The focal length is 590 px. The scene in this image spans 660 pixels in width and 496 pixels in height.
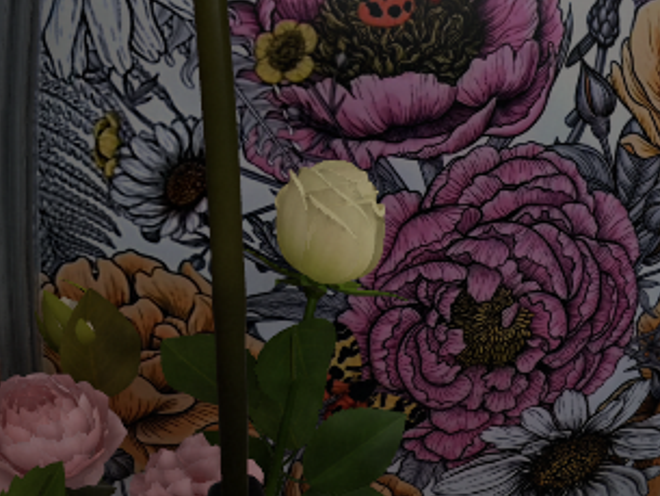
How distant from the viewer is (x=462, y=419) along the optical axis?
0.631m

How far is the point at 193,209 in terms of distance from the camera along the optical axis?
547 mm

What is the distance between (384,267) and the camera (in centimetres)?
57.7

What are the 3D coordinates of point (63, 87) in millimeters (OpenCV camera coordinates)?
(-247, -150, 501)

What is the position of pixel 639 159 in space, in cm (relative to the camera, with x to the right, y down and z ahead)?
(33.0, -8.9, 56.8)

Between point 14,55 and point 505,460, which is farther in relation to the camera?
point 505,460

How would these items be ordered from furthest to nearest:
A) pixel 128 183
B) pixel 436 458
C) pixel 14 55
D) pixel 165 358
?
pixel 436 458
pixel 128 183
pixel 14 55
pixel 165 358

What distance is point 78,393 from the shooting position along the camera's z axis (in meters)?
0.247

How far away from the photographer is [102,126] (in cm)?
51.7

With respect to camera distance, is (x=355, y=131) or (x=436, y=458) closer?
(x=355, y=131)

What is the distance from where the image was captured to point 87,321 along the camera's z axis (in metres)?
0.275

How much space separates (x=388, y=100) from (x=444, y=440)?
0.372 meters

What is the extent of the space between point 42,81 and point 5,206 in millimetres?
125

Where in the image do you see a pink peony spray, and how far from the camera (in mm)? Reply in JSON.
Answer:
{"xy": [100, 354], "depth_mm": 280}

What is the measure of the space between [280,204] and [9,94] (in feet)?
1.073

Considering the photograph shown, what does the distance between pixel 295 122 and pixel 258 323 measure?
20.1 cm

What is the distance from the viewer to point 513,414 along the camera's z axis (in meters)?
0.634

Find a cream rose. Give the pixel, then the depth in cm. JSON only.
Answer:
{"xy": [334, 241], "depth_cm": 26.5}

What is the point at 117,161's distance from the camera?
528 millimetres
